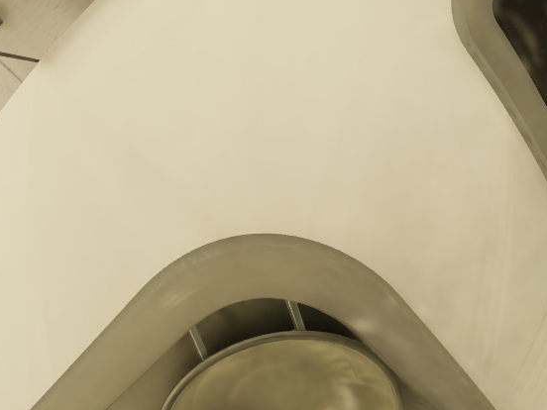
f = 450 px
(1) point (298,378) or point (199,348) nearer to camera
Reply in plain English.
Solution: The nearer one is point (199,348).
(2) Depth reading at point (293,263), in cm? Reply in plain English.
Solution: It's 9.1 centimeters away.
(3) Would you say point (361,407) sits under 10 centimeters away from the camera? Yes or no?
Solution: no
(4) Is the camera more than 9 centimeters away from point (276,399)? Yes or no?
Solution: yes
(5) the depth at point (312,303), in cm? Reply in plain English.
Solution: About 9.5 centimeters.
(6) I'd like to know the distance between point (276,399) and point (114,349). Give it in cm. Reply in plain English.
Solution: Roughly 11.0 centimeters in a straight line.
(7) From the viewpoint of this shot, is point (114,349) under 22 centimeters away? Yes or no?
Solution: yes
